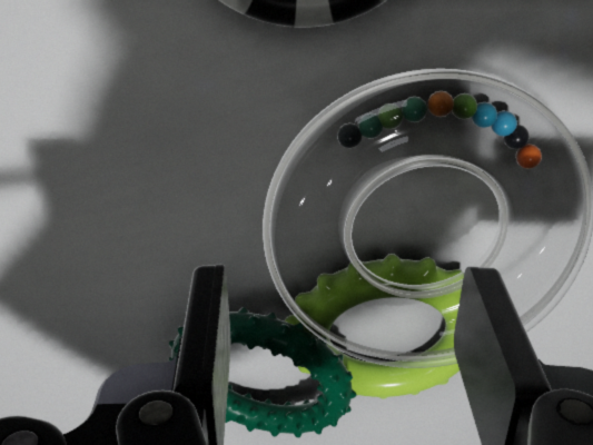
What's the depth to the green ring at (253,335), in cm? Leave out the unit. 22
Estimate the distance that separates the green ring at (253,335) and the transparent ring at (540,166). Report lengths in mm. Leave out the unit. 96
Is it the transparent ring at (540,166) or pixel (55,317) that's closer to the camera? transparent ring at (540,166)
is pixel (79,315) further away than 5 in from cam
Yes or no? Yes
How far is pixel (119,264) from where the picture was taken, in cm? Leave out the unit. 22
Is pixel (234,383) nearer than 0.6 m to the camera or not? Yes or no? Yes
